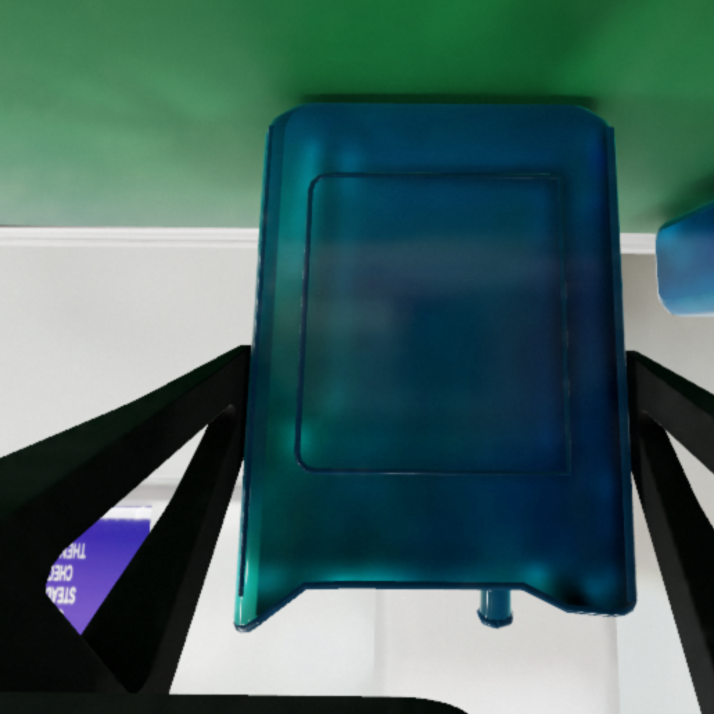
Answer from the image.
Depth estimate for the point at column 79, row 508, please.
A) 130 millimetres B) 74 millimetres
B)

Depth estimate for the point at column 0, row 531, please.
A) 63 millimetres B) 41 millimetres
A)

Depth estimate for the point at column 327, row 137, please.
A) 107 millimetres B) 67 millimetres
A)

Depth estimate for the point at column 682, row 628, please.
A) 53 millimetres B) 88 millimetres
B)

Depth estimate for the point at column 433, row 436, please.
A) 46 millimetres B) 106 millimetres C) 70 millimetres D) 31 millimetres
B)

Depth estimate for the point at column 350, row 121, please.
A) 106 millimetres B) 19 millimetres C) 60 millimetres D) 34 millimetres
A)

